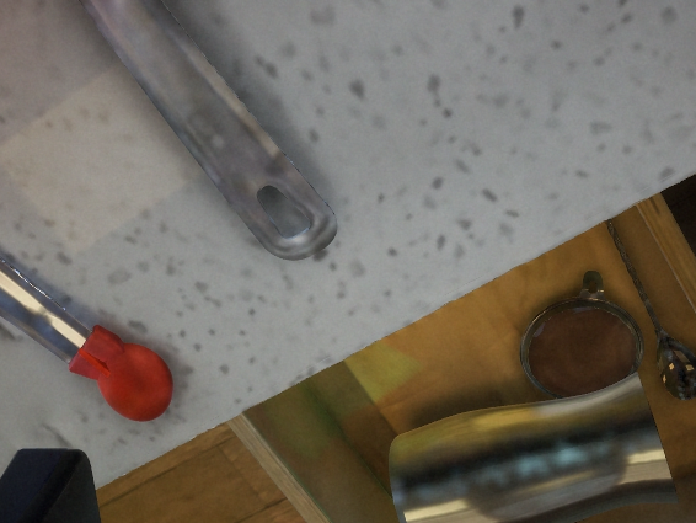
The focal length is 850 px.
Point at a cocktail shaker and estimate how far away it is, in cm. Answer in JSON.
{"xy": [615, 451], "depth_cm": 48.1}
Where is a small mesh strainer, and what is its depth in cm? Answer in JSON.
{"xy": [609, 346], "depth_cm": 51.6}
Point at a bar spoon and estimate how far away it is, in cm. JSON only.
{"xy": [688, 377], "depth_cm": 53.3}
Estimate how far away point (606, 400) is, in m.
0.50
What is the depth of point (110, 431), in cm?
22.1
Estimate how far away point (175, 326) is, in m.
0.21
